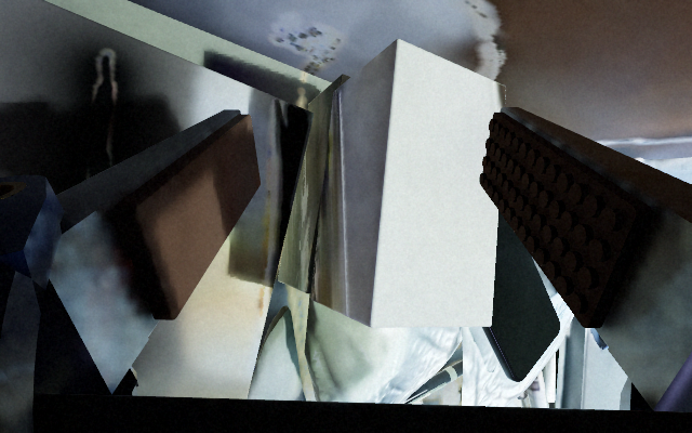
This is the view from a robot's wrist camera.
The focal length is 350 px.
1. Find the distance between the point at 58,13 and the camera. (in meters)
Estimated at 0.157 m.
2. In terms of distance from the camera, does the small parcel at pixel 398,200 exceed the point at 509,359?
no
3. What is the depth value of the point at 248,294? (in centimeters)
It's about 19.1 cm away.
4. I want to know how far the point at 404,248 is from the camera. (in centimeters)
Approximately 14.5 cm.
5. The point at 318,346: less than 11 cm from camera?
no
